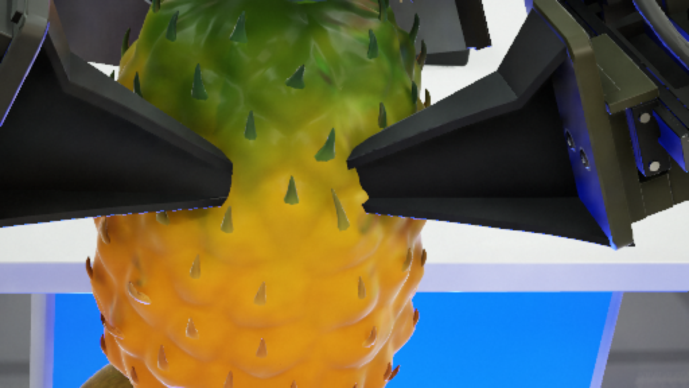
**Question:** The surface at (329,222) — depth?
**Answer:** about 14.2 in

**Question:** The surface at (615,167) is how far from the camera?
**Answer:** about 13.6 in

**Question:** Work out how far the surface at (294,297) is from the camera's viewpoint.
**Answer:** about 14.5 in

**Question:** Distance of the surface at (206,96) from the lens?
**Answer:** about 13.9 in

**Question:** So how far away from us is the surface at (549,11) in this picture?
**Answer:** about 13.5 in

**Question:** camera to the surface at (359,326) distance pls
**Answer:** about 15.1 in

